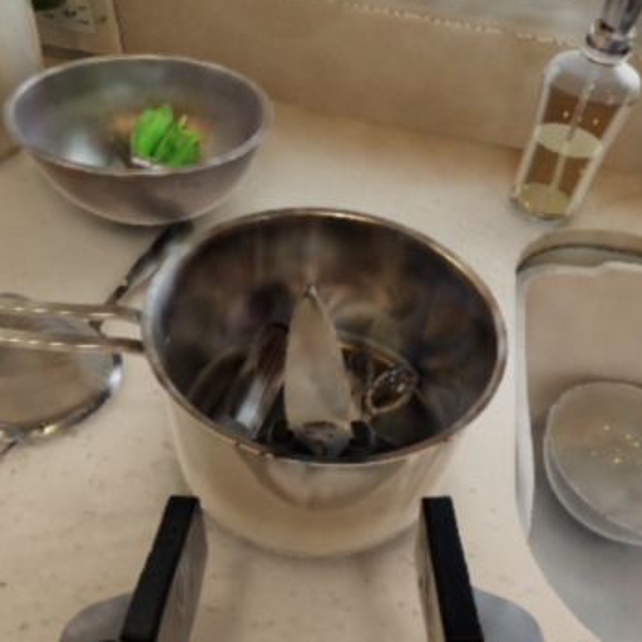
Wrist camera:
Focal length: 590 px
At what distance from the camera does the clear soap dispenser near [579, 88] appear?

46.5 centimetres from the camera.

The steel bowl near [110, 99]: how much farther than the silver strainer near [39, 394]?

Roughly 21.7 centimetres farther from the camera.

Tell me how far into the scene the point at [60, 603] sits, measured from the camera.

About 27.7 centimetres from the camera.

In this picture, how far from the camera is the silver pot near [396, 318]?

37.5 centimetres, roughly.

In terms of distance to the camera, which is greater: the point at [399, 394] or the point at [138, 34]?

The point at [138, 34] is further.

How far does the camera sit from the point at [219, 192]?

Depth: 46.5 centimetres.

What's the distance to the point at [539, 253] from the camera position?

It's about 55.2 centimetres away.

Tell me how far into the scene the point at [308, 637] sits, measured from the camera.

It's about 27.3 centimetres away.

